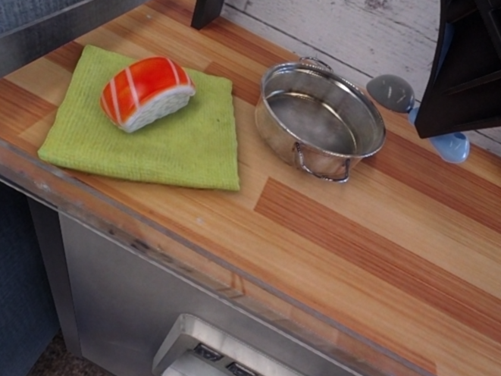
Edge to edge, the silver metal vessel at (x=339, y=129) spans 0.089 meters.
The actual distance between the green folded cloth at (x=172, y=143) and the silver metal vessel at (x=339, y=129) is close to 0.141 meters.
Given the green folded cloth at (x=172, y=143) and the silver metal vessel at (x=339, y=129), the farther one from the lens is the silver metal vessel.
